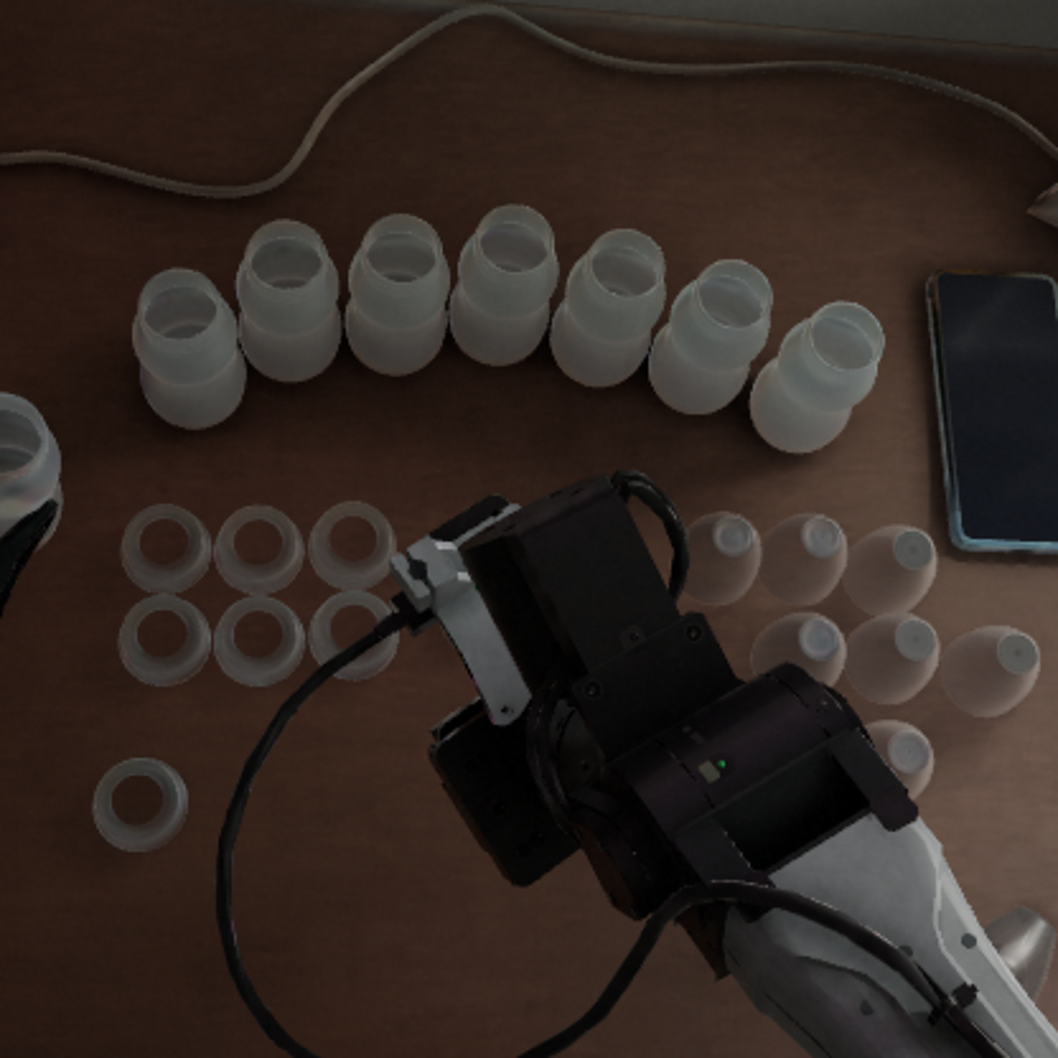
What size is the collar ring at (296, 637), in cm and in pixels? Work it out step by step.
Actual size ≈ 4.4 cm
Opposite edges: (227, 673), (291, 610)
Size in the image = √((291 − 227)² + (673 − 610)²) = 90 px
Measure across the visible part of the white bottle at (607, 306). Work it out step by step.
Actual size ≈ 4.5 cm
Opposite edges: (567, 291), (653, 324)
Size in the image = √((653 − 567)² + (324 − 291)²) = 92 px
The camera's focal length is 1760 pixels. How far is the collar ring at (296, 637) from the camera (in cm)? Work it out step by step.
Depth = focal length × actual size ÷ size in the image = 1760 × 4.4 ÷ 90 = 86.0 cm
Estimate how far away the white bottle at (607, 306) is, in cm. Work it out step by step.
Depth = focal length × actual size ÷ size in the image = 1760 × 4.5 ÷ 92 = 86.1 cm
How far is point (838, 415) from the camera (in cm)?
88.6
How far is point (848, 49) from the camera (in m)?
1.016
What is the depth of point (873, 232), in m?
0.980
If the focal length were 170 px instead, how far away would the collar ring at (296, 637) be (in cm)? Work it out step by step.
Depth = focal length × actual size ÷ size in the image = 170 × 4.4 ÷ 90 = 8.3 cm
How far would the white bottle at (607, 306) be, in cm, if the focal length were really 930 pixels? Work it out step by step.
Depth = focal length × actual size ÷ size in the image = 930 × 4.5 ÷ 92 = 45.5 cm
